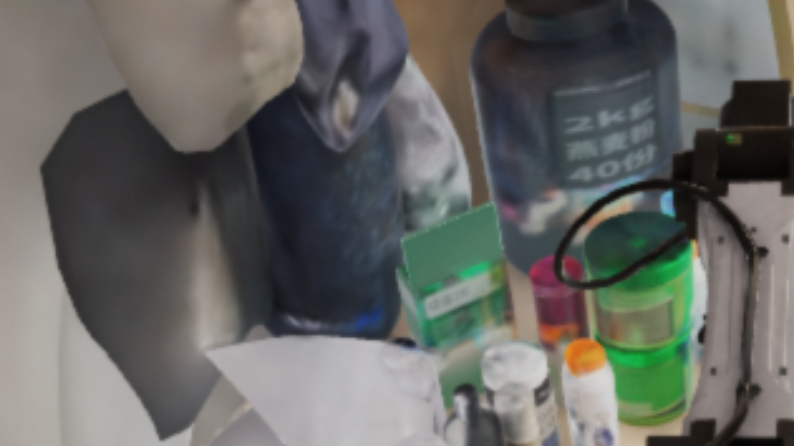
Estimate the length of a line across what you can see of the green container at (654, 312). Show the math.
Physical size ≈ 9.2 cm
Edge pixels: (594, 330), (695, 300)
Size in pixels = √((695 - 594)² + (330 - 300)²) = 105 px
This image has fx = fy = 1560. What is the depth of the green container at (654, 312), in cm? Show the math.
Distance from the camera = focal length · physical size / size in pixels = 1560 · 9.2 / 105 = 136.7 cm
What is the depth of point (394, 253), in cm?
146.6
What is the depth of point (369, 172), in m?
1.39
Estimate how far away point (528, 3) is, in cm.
144.3
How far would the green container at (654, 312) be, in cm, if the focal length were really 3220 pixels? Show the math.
Distance from the camera = focal length · physical size / size in pixels = 3220 · 9.2 / 105 = 282.1 cm
